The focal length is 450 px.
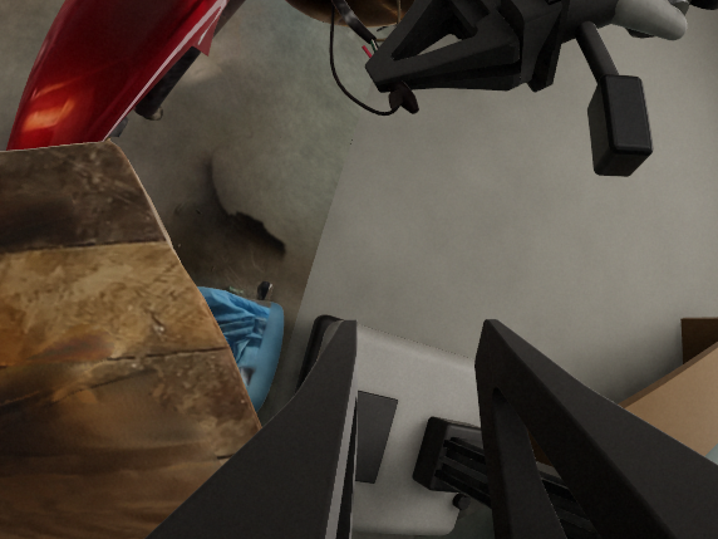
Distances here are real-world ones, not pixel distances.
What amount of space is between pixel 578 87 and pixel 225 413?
76.16 inches

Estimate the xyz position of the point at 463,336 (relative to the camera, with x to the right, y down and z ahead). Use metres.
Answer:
(0.307, 0.193, 1.268)

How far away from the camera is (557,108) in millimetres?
1540

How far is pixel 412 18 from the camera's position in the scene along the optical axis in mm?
214

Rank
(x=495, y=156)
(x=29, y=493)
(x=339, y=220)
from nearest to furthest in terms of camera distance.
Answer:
(x=29, y=493) < (x=339, y=220) < (x=495, y=156)

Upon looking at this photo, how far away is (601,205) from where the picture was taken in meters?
1.587

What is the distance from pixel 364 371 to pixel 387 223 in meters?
0.442

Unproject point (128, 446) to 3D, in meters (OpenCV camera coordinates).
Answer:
(-0.086, 0.065, 0.141)

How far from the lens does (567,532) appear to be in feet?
1.795

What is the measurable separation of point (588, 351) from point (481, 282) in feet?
1.887

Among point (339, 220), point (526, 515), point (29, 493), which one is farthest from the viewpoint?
point (339, 220)

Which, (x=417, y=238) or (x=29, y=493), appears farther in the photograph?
(x=417, y=238)

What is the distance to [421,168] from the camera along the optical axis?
126.2cm

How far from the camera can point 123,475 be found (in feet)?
0.455

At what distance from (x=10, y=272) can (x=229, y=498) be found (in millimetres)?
150

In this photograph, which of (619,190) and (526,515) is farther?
(619,190)

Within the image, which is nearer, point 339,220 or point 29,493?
point 29,493

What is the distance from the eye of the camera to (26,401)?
12.7 cm

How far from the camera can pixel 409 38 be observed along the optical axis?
0.220 m

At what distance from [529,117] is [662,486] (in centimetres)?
164.6

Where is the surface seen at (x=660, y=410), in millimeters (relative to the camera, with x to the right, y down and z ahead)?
(808, 365, 958)

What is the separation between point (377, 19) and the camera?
379 mm

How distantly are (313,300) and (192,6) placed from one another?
808mm
